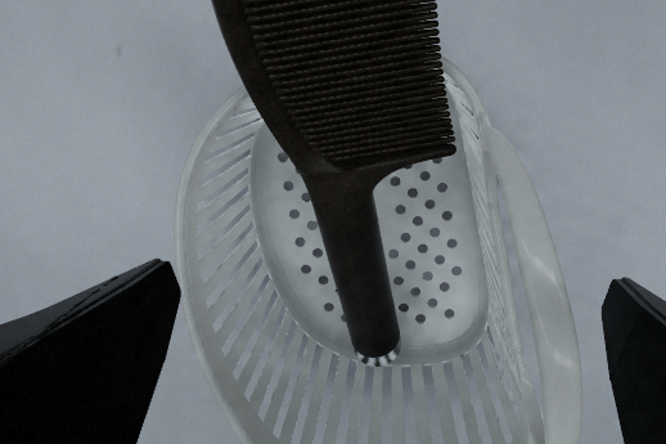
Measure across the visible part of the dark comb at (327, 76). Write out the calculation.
Physical size ≈ 5.1 cm
Opposite edges: (241, 82), (443, 69)
Size in the image = √((443 − 241)² + (82 − 69)²) = 202 px
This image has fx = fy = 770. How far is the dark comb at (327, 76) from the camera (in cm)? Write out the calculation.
Depth = focal length × physical size / size in the image = 770 × 5.1 / 202 = 19.4 cm
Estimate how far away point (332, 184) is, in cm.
21.9
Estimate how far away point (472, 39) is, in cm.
29.2
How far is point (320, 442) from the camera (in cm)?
32.1
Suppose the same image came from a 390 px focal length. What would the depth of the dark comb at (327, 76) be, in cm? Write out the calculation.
Depth = focal length × physical size / size in the image = 390 × 5.1 / 202 = 9.8 cm
